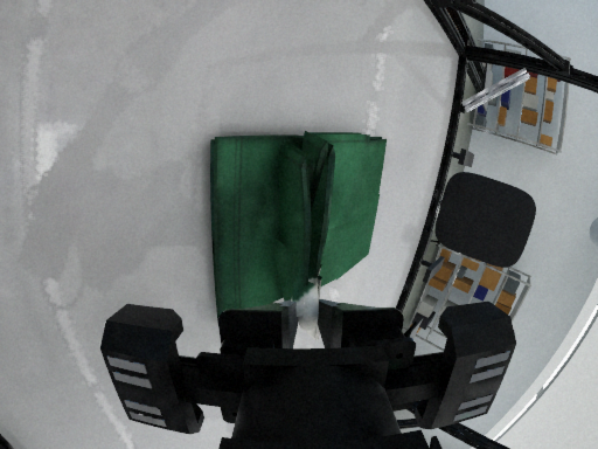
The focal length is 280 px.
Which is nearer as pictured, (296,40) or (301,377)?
(301,377)

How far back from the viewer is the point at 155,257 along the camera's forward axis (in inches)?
6.41

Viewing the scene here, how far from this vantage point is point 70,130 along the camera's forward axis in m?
0.101

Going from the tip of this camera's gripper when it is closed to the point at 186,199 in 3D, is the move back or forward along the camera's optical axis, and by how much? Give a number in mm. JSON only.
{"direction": "back", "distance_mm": 23}

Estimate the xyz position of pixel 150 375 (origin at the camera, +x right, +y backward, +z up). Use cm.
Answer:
(-5.9, -8.8, -6.0)

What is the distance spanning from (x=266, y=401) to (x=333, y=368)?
2.3 centimetres

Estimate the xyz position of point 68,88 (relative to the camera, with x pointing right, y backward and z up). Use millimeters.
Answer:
(-113, -91, 66)

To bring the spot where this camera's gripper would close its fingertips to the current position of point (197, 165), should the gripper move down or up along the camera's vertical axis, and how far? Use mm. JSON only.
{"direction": "up", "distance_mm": 91}

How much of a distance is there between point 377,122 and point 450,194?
1.331m

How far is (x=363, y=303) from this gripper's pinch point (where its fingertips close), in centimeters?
29.8

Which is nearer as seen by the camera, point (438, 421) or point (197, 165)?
point (438, 421)

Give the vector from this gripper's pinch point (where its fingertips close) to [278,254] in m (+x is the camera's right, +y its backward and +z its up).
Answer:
(-0.022, -0.034, 0.031)

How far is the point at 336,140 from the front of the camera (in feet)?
0.689

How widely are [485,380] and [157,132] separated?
0.677 ft

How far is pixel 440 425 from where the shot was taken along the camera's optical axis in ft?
0.306

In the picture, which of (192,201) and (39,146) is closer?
(39,146)

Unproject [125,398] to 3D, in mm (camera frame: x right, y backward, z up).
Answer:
(-78, -91, -78)

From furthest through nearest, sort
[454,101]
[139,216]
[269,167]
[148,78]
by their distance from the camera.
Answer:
[454,101] > [269,167] > [139,216] > [148,78]

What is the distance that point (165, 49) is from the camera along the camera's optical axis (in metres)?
0.120

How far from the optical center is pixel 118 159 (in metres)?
0.126

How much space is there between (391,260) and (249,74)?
16.13 inches

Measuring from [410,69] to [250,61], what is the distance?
0.256 meters

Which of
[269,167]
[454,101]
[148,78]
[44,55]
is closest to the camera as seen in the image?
[44,55]

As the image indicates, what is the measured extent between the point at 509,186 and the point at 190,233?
1.574m

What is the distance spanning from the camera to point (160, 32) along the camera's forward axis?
11.3 centimetres

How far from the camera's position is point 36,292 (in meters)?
0.106

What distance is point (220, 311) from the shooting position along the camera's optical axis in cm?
20.8
